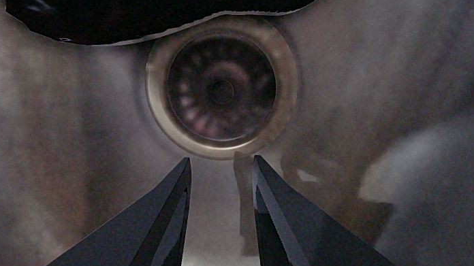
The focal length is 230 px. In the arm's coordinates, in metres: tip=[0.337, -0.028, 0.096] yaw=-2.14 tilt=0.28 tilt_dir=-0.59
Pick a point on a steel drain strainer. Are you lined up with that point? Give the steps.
Steel drain strainer: pixel (207, 80)
Where the gripper would land: (222, 126)
Gap right in the picture ≈ -0.011 m
Gap up in the picture ≈ 0.033 m
Picture right, in the arm's axes = (cos(yaw), sin(yaw)) = (cos(-2.14), sin(-2.14)) = (-0.539, -0.842)
Picture up, in the arm's axes = (-sin(yaw), cos(yaw)) = (0.842, -0.539)
Move = gap right × picture right + gap up × picture up = -0.011 × (-0.539, -0.842) + 0.033 × (0.842, -0.539) = (0.034, -0.009) m
Target = tip + move = (0.337, -0.028) + (0.034, -0.009) = (0.371, -0.037) m
Length of the move = √(0.034² + (-0.009)²) = 0.035 m
Lined up (within 0.02 m)? 0.035 ≥ 0.02, so no
